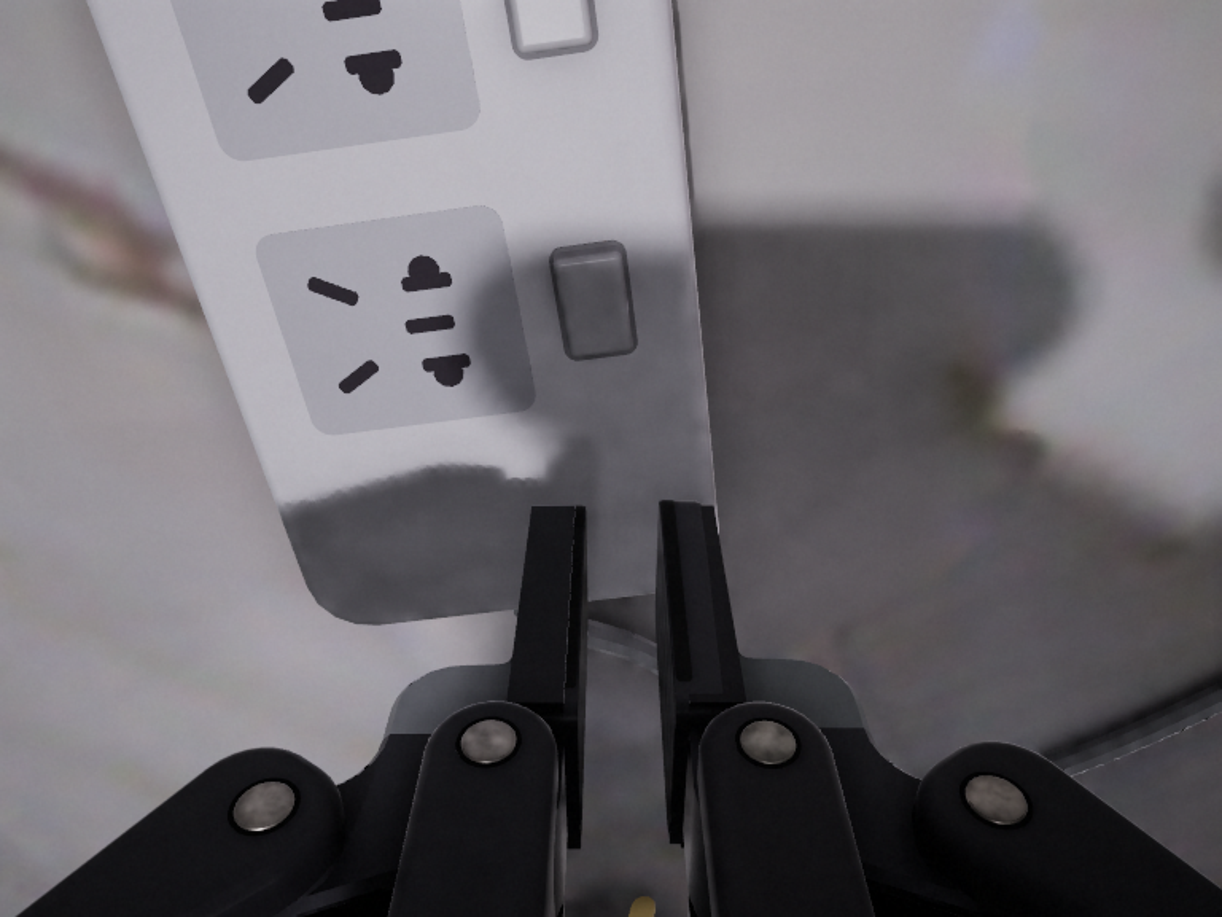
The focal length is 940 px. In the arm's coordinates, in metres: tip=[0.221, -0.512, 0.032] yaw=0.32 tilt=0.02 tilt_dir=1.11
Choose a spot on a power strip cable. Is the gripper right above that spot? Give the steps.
Power strip cable: at (1179, 714)
Where the gripper would land: (617, 464)
Gap right in the image ~ 0.130 m
Gap up in the image ~ -0.084 m
Image right, in the arm's axes = (cos(yaw), sin(yaw)) = (cos(0.32), sin(0.32)) = (0.949, 0.315)
Image up, in the arm's axes = (-sin(yaw), cos(yaw)) = (-0.315, 0.949)
Move = gap right * image right + gap up * image up = 0.130 * (0.949, 0.315) + (-0.084) * (-0.315, 0.949) = (0.150, -0.039) m
New position = tip + move = (0.221, -0.512) + (0.150, -0.039) = (0.371, -0.551) m
Distance to move = sqrt(0.150**2 + (-0.039)**2) = 0.155 m
Lined up (within 0.02 m)? 0.155 >= 0.02, so no
